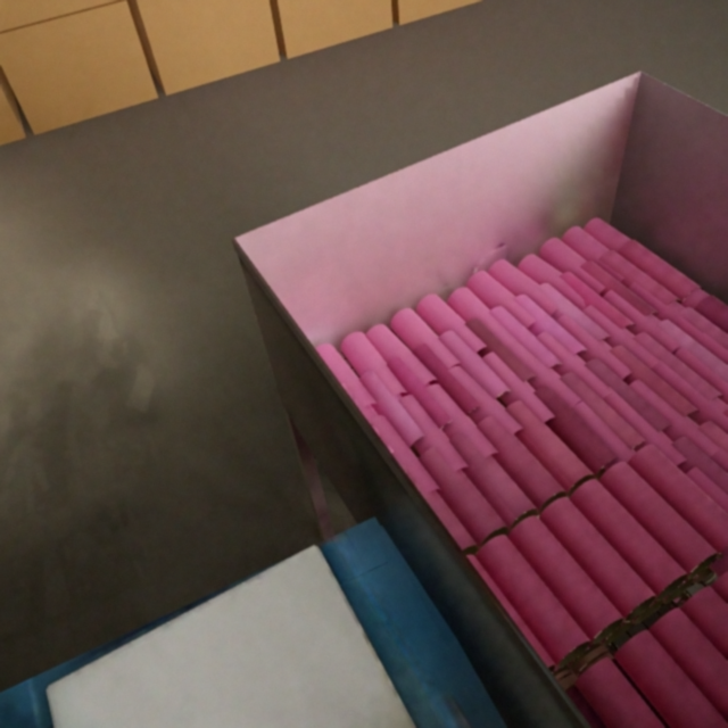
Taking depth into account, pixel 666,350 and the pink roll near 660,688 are 58.0cm apart.
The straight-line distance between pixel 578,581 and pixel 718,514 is 21.9cm.
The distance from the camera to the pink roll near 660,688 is 81.9cm.
